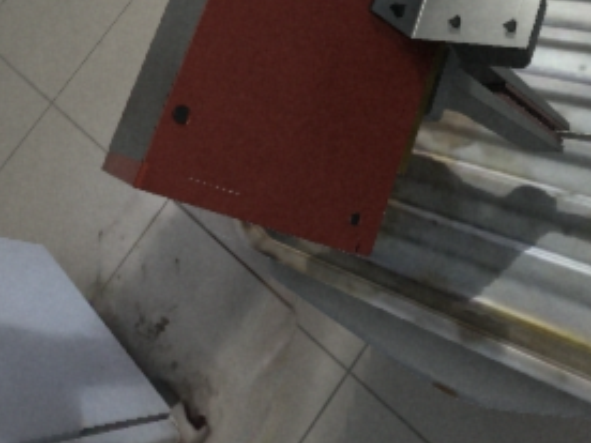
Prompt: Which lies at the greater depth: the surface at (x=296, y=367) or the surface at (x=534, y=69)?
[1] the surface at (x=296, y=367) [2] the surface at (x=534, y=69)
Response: 1

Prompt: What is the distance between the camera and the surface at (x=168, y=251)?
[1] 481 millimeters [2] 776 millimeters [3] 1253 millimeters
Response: 3

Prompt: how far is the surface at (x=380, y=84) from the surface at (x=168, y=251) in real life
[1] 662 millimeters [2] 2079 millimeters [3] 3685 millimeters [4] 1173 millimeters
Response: 4

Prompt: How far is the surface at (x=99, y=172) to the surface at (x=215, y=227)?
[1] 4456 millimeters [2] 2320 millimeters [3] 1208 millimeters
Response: 3

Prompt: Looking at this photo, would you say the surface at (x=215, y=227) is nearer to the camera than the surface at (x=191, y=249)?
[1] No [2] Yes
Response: 2

